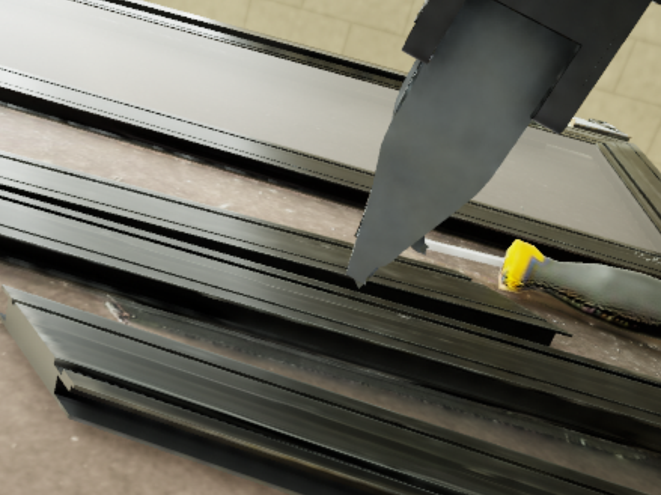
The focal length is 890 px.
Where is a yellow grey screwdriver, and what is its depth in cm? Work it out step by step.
Pixel: (616, 295)
Endpoints: (579, 312), (592, 263)
Size in the image = √((592 - 579)² + (312 - 263)²) = 51 px
Physical size ≈ 2.5 cm
Distance from the camera = focal length · physical size / size in the image = 890 · 2.5 / 51 = 43.6 cm
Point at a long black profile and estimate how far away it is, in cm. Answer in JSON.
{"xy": [21, 221], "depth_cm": 34.9}
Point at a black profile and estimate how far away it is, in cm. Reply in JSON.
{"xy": [288, 422], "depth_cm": 26.1}
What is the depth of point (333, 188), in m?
0.51
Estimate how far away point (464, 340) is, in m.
0.34
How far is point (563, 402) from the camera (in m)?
0.33
